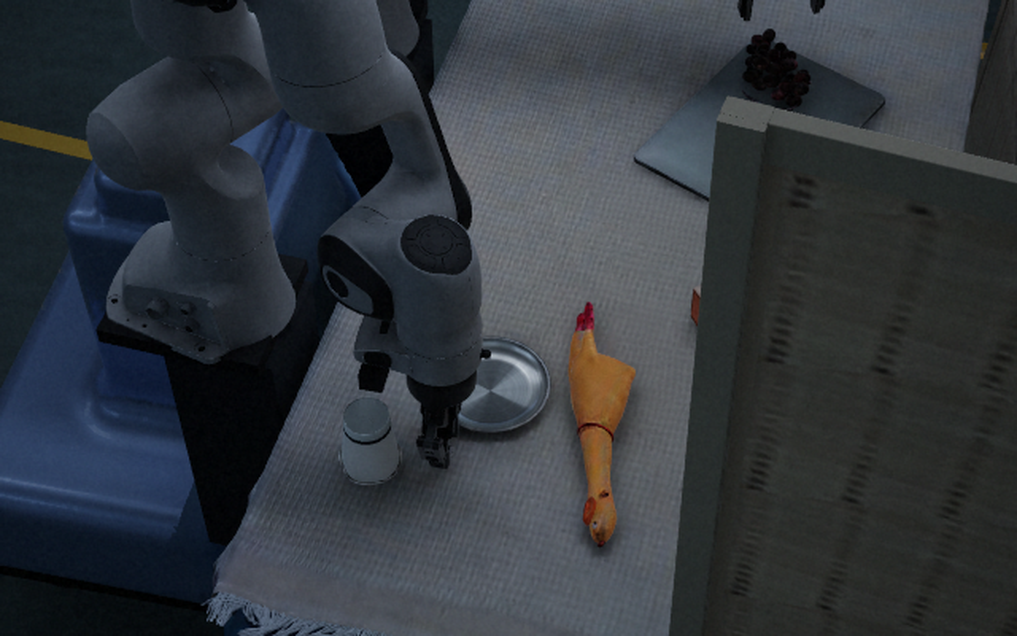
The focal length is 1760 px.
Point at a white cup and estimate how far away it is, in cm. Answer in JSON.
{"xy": [372, 452], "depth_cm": 192.4}
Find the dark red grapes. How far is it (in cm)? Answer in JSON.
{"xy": [760, 59], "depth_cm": 231.2}
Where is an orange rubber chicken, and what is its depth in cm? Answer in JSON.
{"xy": [588, 374], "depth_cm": 198.9}
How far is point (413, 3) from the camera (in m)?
2.44
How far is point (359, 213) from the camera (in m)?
1.77
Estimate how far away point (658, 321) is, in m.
2.11
